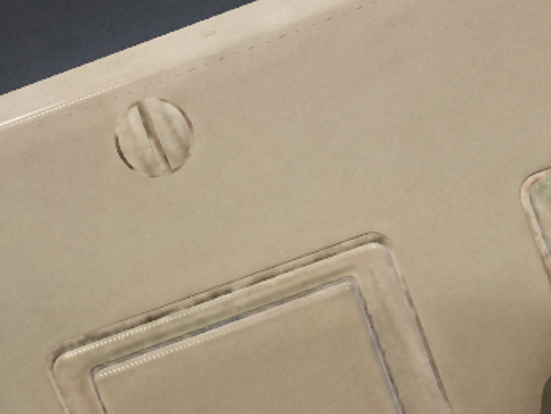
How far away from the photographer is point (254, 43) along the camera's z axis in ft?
0.265

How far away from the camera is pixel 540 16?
78mm

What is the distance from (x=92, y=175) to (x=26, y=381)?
20 millimetres

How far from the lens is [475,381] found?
81 millimetres

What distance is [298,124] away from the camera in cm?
8.1

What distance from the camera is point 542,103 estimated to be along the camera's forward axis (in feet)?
0.258

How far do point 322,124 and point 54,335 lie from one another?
0.102 feet

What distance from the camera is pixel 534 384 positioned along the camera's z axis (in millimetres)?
80

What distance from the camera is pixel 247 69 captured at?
81 mm

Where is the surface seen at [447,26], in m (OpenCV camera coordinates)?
(0.015, -0.016, 0.079)

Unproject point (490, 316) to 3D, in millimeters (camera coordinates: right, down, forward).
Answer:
(20, 10, 80)

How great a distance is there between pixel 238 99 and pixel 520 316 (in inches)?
1.27

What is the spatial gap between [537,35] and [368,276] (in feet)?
0.086

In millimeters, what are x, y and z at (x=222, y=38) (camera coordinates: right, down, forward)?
(-5, -15, 81)

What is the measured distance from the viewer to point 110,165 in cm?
8.3

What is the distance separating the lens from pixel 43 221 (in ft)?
0.275
